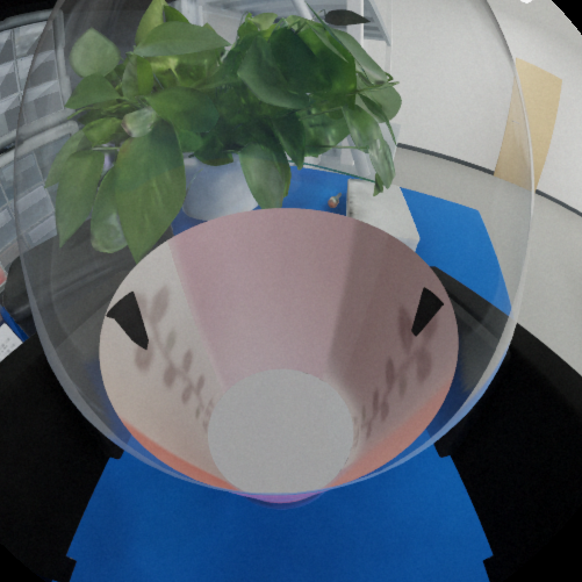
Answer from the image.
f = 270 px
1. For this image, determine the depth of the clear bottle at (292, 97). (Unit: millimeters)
47 mm
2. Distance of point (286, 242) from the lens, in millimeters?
78 mm
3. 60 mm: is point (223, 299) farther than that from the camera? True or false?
true
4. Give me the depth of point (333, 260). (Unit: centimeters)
7.8 cm
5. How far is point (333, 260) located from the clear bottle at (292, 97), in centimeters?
4.7 cm
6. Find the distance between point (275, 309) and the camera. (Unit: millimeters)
96 mm
